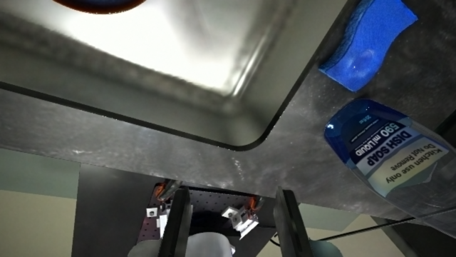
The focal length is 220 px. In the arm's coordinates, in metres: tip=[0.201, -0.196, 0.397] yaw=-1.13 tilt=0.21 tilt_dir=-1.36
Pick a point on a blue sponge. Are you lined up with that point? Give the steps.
Blue sponge: at (375, 23)
Where the gripper would land: (191, 51)
Error right in the picture ≈ 0.214 m
Error up in the picture ≈ 0.062 m
Picture right, in the arm's axes = (cos(yaw), sin(yaw)) = (cos(-1.13), sin(-1.13)) = (0.427, -0.904)
Picture up, in the arm's axes = (-sin(yaw), cos(yaw)) = (0.904, 0.427)
Move = error right × picture right + error up × picture up = 0.214 × (0.427, -0.904) + 0.062 × (0.904, 0.427) = (0.147, -0.167) m
New position = tip + move = (0.201, -0.196) + (0.147, -0.167) = (0.348, -0.363) m
Distance to move = √(0.147² + (-0.167)²) = 0.222 m
Lined up (within 0.02 m)? 0.222 ≥ 0.02, so no
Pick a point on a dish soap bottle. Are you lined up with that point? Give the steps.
Dish soap bottle: at (389, 150)
Where the gripper would land: (191, 51)
Error right in the picture ≈ 0.227 m
Error up in the picture ≈ -0.075 m
Picture right, in the arm's axes = (cos(yaw), sin(yaw)) = (cos(-1.13), sin(-1.13)) = (0.427, -0.904)
Picture up, in the arm's axes = (-sin(yaw), cos(yaw)) = (0.904, 0.427)
Move = error right × picture right + error up × picture up = 0.227 × (0.427, -0.904) + (-0.075) × (0.904, 0.427) = (0.029, -0.237) m
New position = tip + move = (0.201, -0.196) + (0.029, -0.237) = (0.230, -0.433) m
Distance to move = √(0.029² + (-0.237)²) = 0.239 m
Lined up (within 0.02 m)? 0.239 ≥ 0.02, so no
